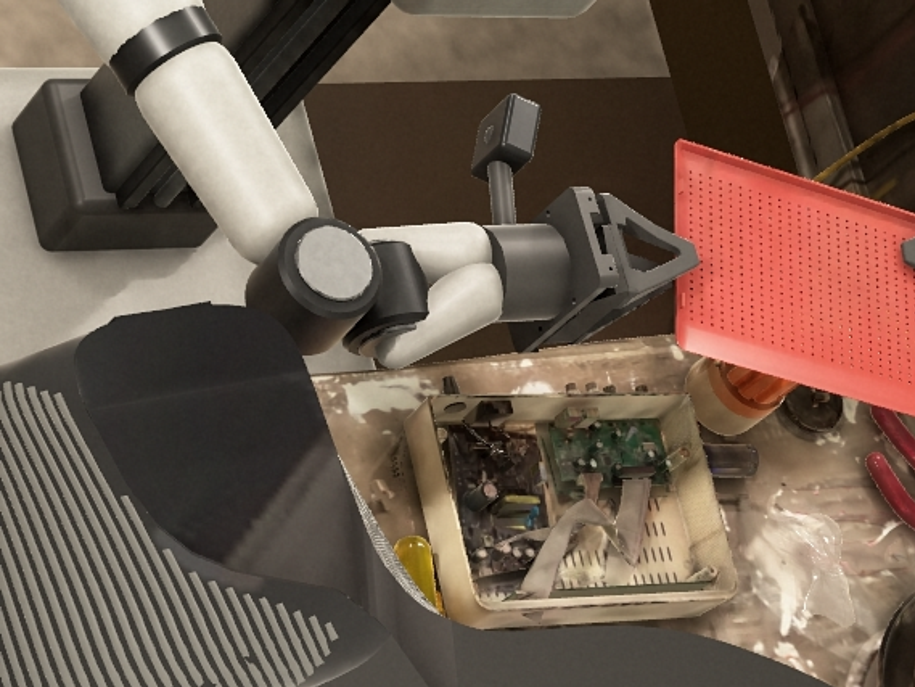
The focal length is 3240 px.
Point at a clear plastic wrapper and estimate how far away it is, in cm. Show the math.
Pixel: (820, 544)
Edge pixels: (807, 516), (823, 616)
Span in pixels = √((823 − 807)² + (616 − 516)²) = 101 px
Physical span ≈ 7.2 cm
Depth = focal length × physical span / span in pixels = 3240 × 7.2 / 101 = 231.0 cm
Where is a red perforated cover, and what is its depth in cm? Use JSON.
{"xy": [803, 279], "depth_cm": 202.3}
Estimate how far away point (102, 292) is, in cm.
278.7
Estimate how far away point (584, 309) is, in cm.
191.2
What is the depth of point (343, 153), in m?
3.224
